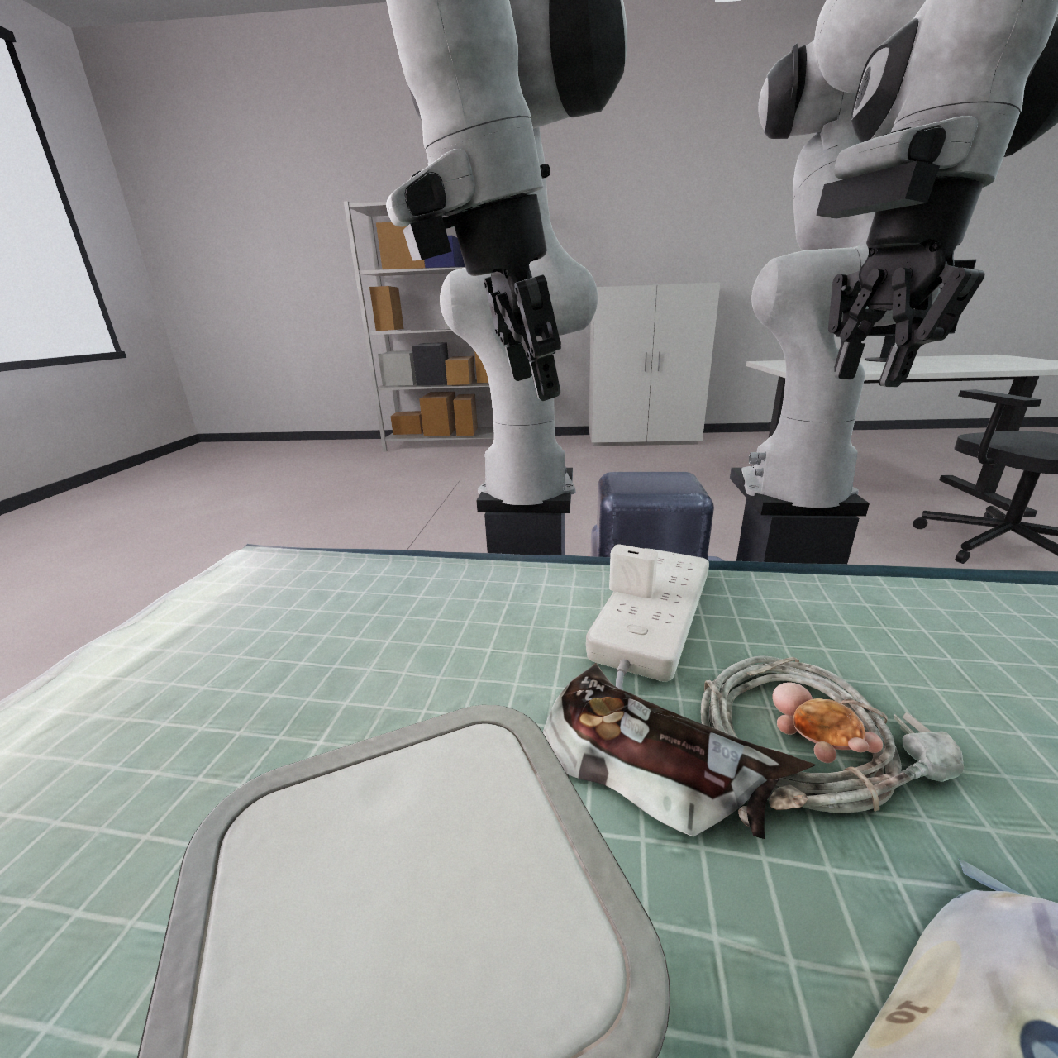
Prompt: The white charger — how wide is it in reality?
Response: 5.2 cm

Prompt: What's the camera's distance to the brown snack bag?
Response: 37.9 cm

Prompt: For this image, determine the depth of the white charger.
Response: 55.1 cm

